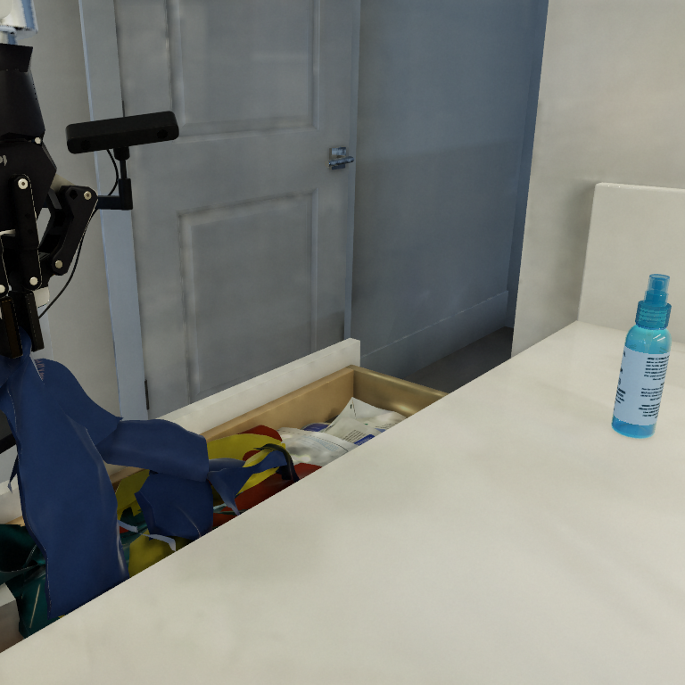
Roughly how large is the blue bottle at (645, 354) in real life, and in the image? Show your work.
Real size ~ 10.3 cm
Edge pixels: (632, 437), (654, 306)
Size in pixels = sqrt((654 - 632)**2 + (437 - 306)**2) = 133 px
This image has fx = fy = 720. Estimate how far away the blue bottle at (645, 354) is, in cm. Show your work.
Depth = focal length * real size / size in pixels = 720 * 10.3 / 133 = 55.8 cm
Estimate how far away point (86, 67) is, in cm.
164.5
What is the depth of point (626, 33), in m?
0.718
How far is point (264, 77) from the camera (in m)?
2.017
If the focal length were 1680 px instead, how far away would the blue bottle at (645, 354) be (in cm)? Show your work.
Depth = focal length * real size / size in pixels = 1680 * 10.3 / 133 = 130.1 cm
